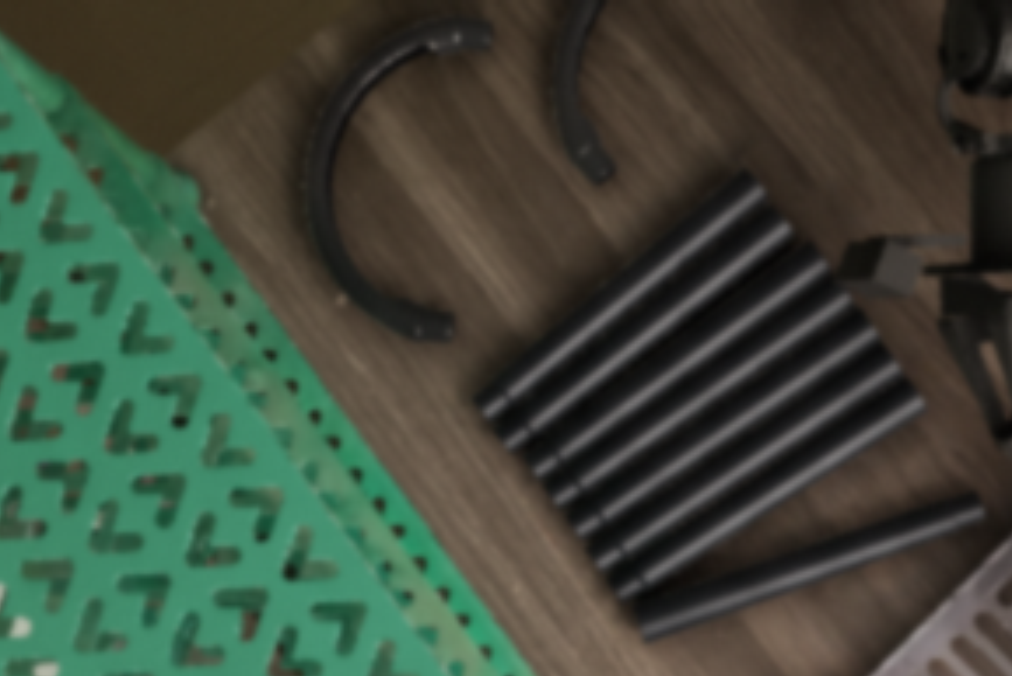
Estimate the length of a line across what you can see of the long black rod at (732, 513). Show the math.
Physical span: about 21.0 cm
Endpoints: (615, 591), (918, 392)
Span in the image = sqrt((918 - 615)^2 + (591 - 392)^2) = 363 px
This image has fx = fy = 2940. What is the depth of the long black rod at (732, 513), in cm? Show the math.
Depth = focal length * physical span / span in the image = 2940 * 21.0 / 363 = 170.1 cm
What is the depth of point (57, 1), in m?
2.564
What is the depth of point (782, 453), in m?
1.713
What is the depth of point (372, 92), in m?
1.767
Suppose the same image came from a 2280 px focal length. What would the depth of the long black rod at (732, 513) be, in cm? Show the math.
Depth = focal length * physical span / span in the image = 2280 * 21.0 / 363 = 131.9 cm
